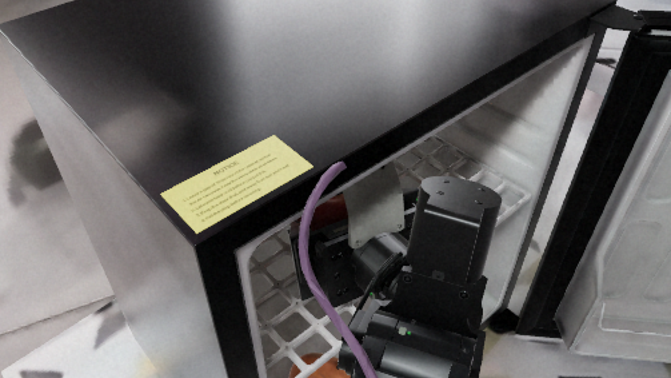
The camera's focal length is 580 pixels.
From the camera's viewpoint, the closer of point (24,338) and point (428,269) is point (428,269).
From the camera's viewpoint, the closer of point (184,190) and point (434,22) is point (184,190).
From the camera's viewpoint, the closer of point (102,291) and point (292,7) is point (292,7).
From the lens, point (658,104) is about 20.5 in away.
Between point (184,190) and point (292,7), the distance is 9.1 in.
